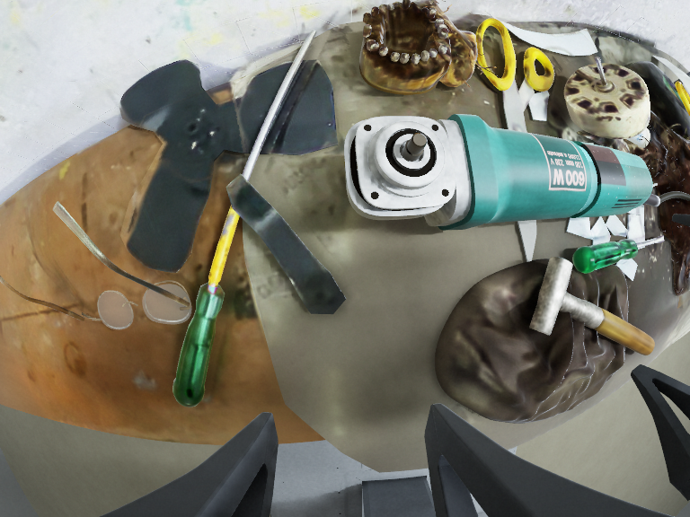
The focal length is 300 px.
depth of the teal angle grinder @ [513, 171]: 0.161 metres
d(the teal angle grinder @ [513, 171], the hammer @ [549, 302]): 0.110 metres
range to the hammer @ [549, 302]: 0.195 metres
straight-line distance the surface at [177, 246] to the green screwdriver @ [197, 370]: 0.102 metres
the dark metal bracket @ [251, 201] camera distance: 0.215 metres
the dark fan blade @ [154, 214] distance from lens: 0.230 metres
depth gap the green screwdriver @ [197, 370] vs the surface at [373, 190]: 0.052 metres
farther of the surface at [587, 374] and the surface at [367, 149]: the surface at [587, 374]
